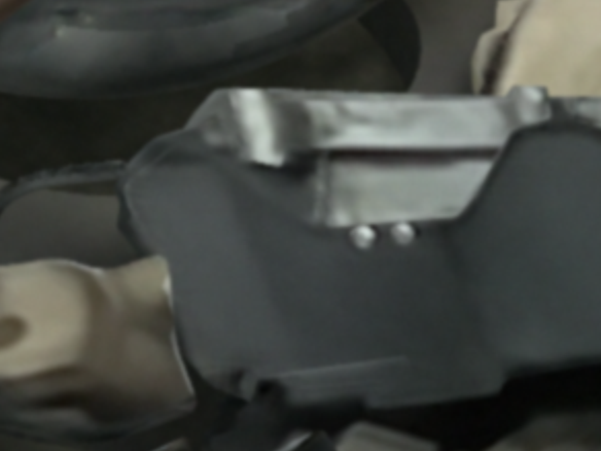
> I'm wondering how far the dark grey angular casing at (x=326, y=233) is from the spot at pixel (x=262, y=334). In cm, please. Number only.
4.0
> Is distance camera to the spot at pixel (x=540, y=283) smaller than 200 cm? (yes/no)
yes
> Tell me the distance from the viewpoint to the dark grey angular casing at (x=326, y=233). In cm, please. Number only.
92.8
